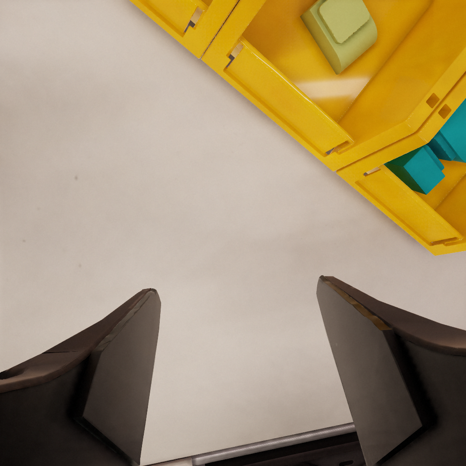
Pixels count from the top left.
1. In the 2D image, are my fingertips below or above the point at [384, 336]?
Above.
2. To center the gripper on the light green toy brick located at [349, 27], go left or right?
Right.
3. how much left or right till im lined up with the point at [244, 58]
Right by 0.5 inches.
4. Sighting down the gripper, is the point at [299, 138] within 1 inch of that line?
Nope.
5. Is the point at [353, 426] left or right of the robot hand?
Right.
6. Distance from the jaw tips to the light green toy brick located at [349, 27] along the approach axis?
6.7 inches.
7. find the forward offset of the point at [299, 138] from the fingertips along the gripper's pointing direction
5.1 inches.
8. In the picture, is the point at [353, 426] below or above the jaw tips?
Below.
